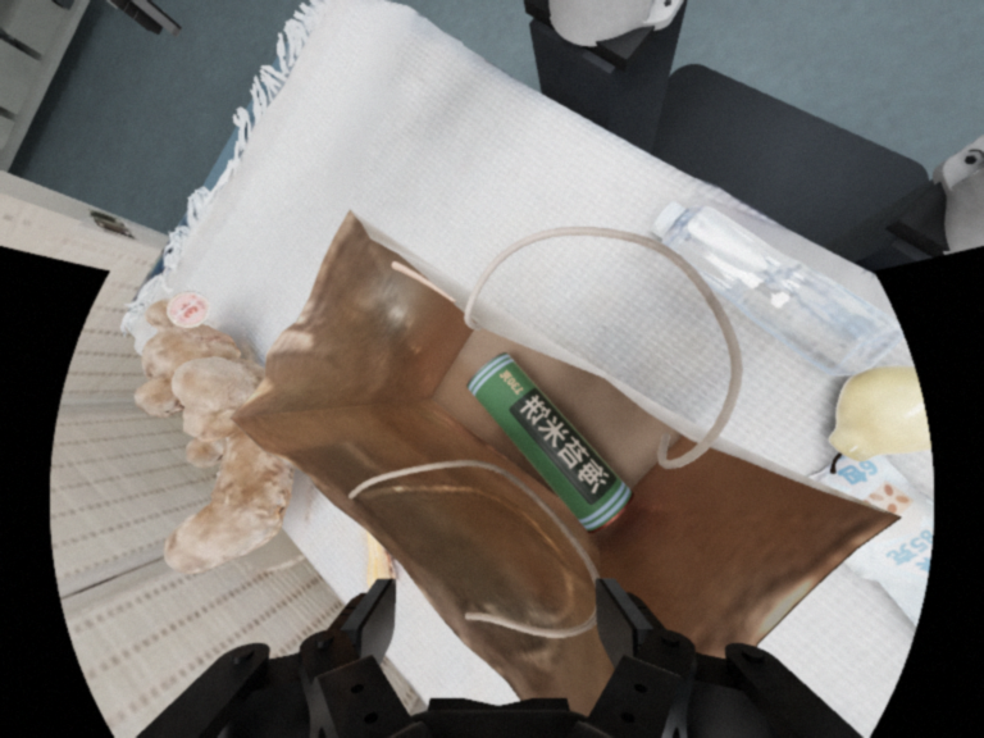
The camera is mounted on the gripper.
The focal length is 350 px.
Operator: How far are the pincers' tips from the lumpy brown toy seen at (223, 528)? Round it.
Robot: 39 cm
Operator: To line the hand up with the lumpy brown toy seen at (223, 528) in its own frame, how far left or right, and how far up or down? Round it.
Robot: left by 30 cm, then down by 5 cm
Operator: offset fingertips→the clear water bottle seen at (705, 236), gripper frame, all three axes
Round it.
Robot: right by 21 cm, then up by 25 cm, then forward by 17 cm
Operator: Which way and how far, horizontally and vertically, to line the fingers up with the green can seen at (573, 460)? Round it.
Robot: right by 8 cm, then up by 3 cm
